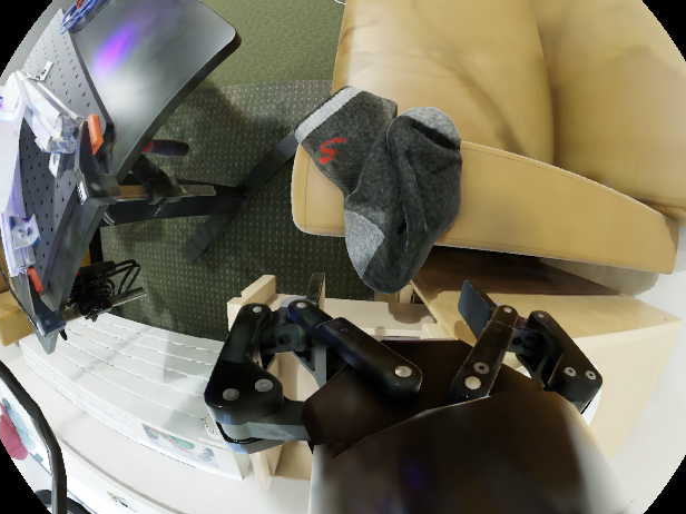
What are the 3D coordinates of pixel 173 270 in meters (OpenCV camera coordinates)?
(-0.712, 0.057, 0.977)

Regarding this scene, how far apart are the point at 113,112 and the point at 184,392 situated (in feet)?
2.14

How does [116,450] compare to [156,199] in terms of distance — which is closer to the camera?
[156,199]

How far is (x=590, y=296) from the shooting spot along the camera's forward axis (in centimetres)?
35.9

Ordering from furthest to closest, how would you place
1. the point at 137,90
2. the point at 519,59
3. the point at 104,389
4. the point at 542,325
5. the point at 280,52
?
the point at 280,52
the point at 104,389
the point at 519,59
the point at 137,90
the point at 542,325

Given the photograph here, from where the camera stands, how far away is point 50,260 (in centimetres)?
21.1

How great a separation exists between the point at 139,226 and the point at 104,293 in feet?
2.65

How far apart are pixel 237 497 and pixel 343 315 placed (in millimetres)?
506

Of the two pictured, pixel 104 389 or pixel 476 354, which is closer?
pixel 476 354

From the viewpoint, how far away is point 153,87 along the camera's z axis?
181mm

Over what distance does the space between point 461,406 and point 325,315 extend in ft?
0.24

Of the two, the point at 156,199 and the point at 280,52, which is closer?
the point at 156,199

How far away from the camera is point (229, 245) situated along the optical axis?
3.106 feet

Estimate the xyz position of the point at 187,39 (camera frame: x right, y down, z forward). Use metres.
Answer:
(-0.153, -0.213, 0.172)

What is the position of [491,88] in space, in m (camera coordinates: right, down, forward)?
(0.293, -0.335, 0.405)

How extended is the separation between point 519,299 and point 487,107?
0.36 m

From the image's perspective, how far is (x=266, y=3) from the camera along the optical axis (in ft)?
2.55

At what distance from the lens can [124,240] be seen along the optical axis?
967 millimetres

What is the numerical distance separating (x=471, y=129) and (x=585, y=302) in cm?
37.6

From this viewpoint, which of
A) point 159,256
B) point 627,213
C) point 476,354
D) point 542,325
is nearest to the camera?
point 476,354

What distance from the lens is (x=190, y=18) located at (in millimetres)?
167

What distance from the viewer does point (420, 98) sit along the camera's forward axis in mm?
417

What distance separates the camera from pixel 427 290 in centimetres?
37.4
